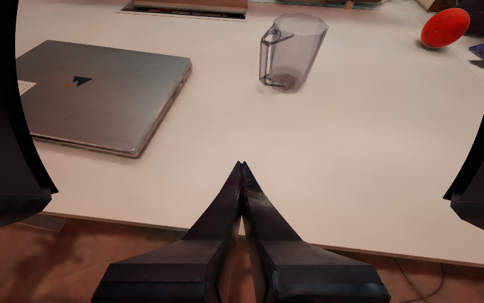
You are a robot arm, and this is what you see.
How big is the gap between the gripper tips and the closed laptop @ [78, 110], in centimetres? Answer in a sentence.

Right now, the closed laptop @ [78, 110] is 29.9 cm from the gripper tips.

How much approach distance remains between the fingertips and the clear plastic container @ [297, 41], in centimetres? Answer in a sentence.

For the fingertips to be even with the clear plastic container @ [297, 41], the arm must advance 20.8 cm.

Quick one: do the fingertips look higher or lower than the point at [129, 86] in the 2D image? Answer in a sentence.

The fingertips are lower in the 2D image.

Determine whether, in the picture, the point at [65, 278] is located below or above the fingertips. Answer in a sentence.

The point at [65, 278] appears below the fingertips in the picture.

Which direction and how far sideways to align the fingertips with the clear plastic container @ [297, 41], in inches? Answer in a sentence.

The side offset from the fingertips to the clear plastic container @ [297, 41] works out to 3.1 in right.

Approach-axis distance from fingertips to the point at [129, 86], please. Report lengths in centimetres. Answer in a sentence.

Moving straight along its axis, the tool tip reaches the level of the point at [129, 86] after 22.2 cm.

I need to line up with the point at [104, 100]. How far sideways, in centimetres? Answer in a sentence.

I need to move sideways to line up with the point at [104, 100], and the move is 21.8 cm left.

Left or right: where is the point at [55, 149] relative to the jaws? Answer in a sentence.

Horizontally, the point at [55, 149] is offset from the gripper to the left.

